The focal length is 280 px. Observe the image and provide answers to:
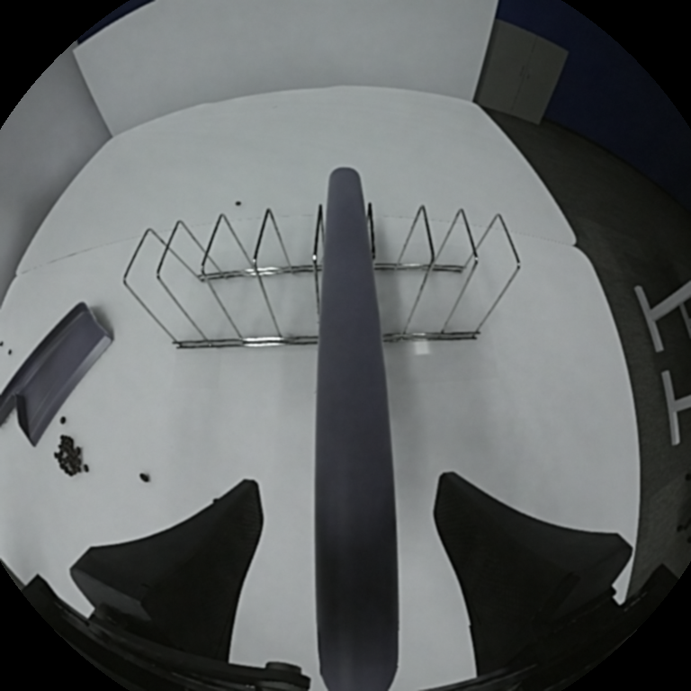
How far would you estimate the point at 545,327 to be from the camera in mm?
267

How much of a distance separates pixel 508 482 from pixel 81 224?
0.793 m

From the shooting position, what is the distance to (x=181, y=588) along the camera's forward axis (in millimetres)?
35

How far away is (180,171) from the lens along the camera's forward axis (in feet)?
1.247

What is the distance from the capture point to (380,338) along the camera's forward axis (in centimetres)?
11.8

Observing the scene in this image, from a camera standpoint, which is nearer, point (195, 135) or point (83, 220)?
point (83, 220)

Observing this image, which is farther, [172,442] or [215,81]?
[215,81]

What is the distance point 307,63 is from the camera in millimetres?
473

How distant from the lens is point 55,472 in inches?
7.48

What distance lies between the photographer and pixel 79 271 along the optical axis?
30.2 cm

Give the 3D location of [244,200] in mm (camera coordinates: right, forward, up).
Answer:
(-140, 335, 201)

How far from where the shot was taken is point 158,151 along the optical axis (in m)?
0.427

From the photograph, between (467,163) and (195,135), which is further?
(195,135)

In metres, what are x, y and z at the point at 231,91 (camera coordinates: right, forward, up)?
(-0.329, 0.526, 0.734)

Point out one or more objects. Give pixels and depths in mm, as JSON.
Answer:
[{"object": "purple grey dustpan", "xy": [52, 379], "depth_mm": 228}, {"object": "purple grey brush", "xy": [365, 567], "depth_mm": 67}, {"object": "silver wire rack", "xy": [261, 273], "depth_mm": 283}]

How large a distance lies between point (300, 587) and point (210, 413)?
0.176 metres

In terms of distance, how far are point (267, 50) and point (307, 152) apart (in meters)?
0.481

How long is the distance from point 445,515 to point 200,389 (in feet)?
0.770
